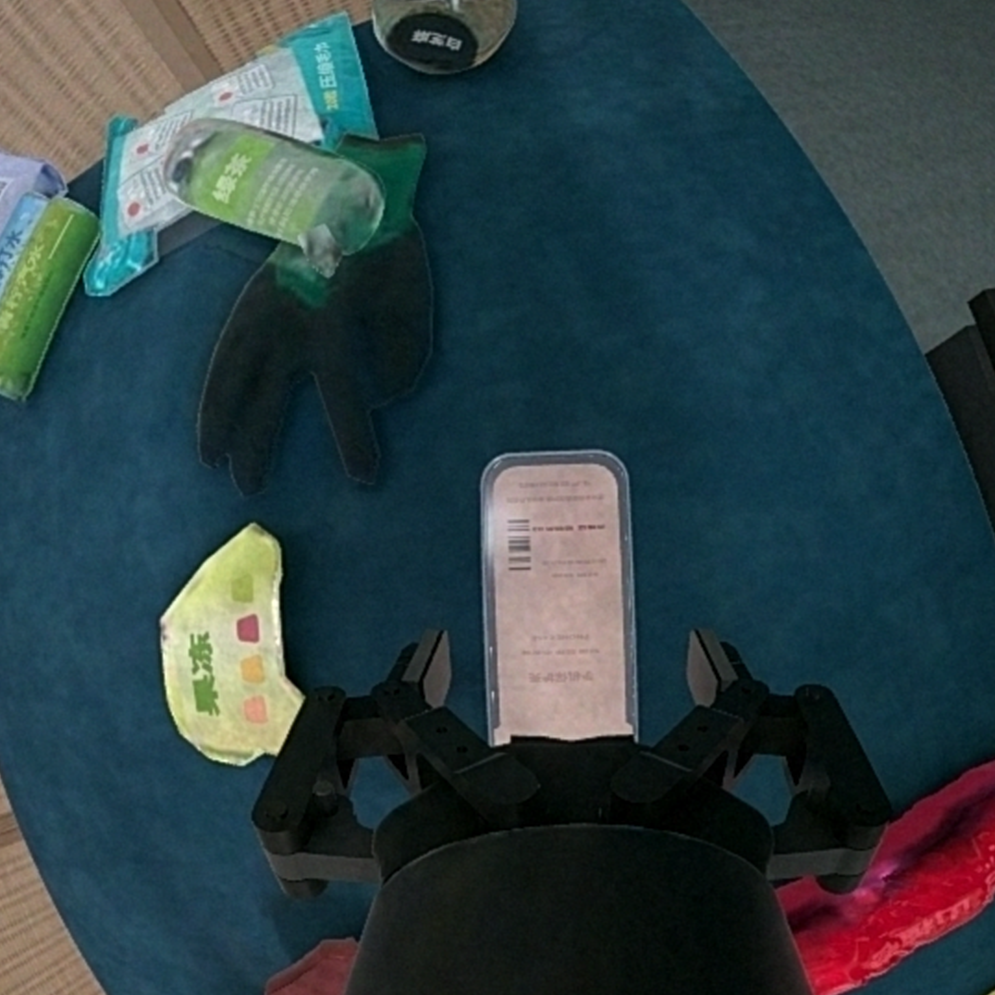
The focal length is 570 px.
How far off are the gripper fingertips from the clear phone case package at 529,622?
53mm
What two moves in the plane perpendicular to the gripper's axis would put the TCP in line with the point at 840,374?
147mm right, 97mm up
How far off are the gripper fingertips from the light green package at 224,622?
170mm
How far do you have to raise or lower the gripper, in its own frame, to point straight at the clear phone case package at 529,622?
14mm down
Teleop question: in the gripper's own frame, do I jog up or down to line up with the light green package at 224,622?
down
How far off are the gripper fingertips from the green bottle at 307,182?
237mm
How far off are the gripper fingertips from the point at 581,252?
203mm
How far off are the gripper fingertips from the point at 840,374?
202mm
